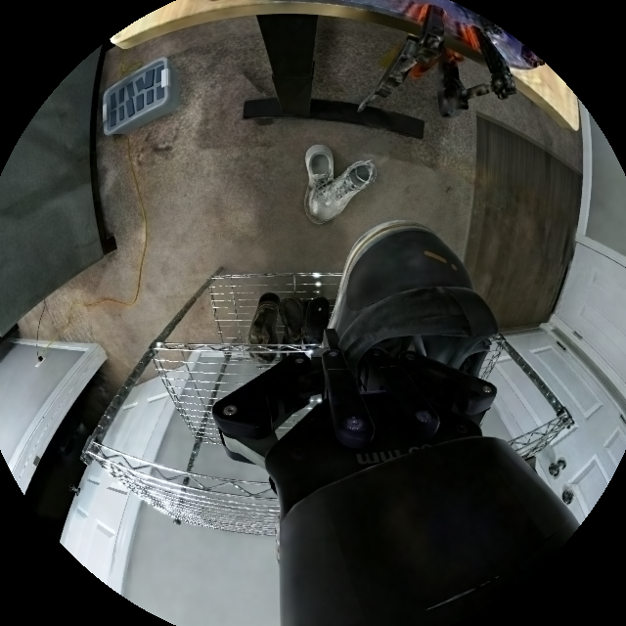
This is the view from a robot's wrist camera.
> Is the metal wire shoe rack at (95,438) on the gripper's right or left side? Tell me briefly.
To grasp the metal wire shoe rack at (95,438), the jaws have to slide left.
